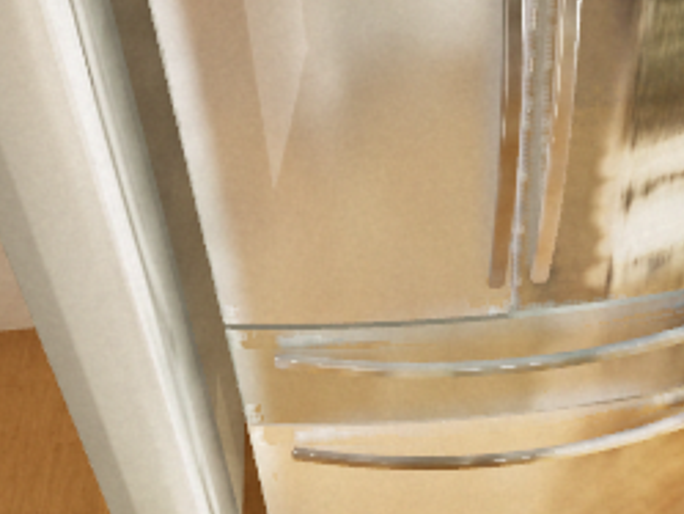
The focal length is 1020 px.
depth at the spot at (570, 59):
118 centimetres.
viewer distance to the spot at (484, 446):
183 centimetres.
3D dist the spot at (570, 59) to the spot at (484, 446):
87 centimetres.
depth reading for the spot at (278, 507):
198 centimetres.
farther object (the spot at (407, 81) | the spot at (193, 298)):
The spot at (193, 298).
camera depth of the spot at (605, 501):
200 centimetres.
